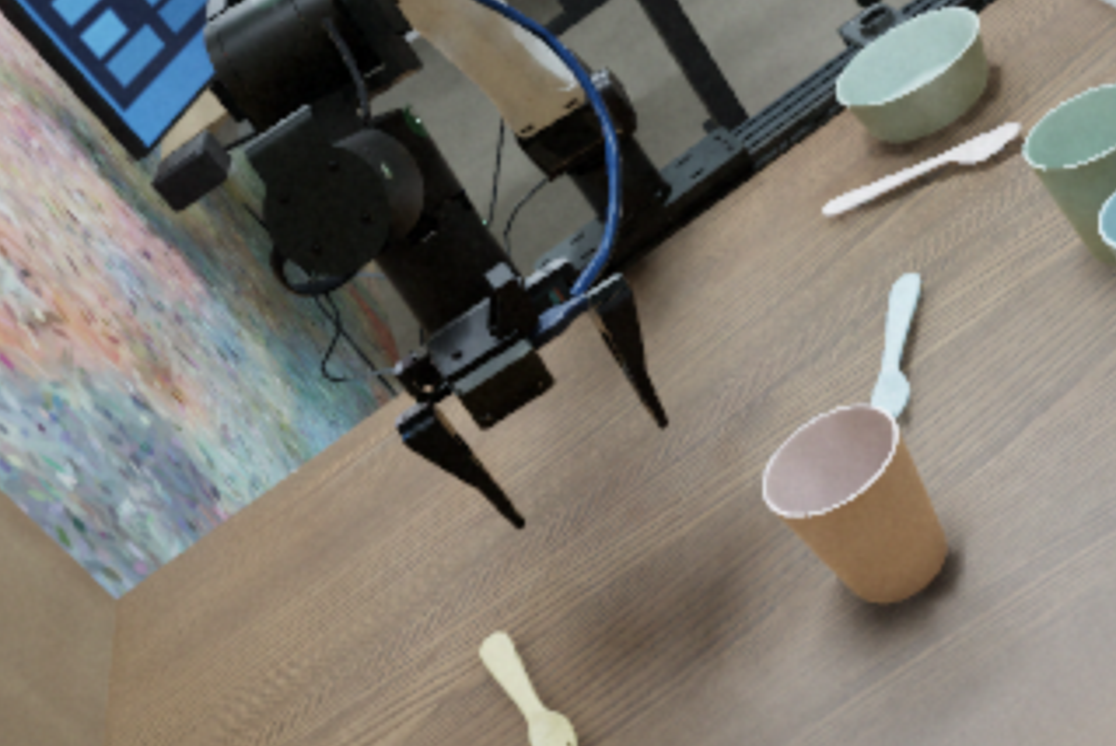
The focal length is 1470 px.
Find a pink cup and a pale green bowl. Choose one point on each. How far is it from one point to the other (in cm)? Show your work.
Pink cup: pixel (858, 460), depth ≈ 77.3 cm
Pale green bowl: pixel (921, 71), depth ≈ 116.2 cm
Gap across the image ≈ 31.5 cm
Depth gap = 116.2 - 77.3 = 38.9 cm
Straight-line distance = √(gap across the image² + depth gap²) = √(31.5² + 38.9²) = 50.1 cm
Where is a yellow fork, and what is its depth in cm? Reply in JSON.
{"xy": [512, 677], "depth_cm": 87.0}
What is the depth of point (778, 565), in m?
0.831
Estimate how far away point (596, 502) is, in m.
0.979
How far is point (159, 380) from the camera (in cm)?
177.0
